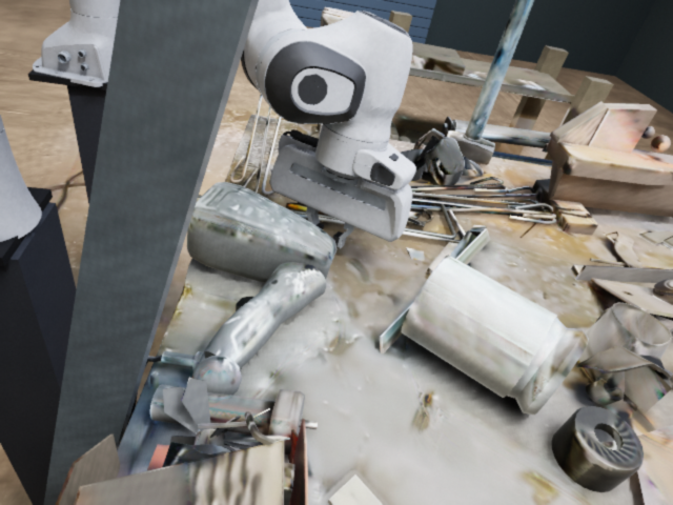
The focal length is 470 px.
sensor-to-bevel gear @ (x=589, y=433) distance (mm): 461
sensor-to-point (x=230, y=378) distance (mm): 439
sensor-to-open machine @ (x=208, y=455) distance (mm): 322
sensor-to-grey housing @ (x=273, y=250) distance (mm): 562
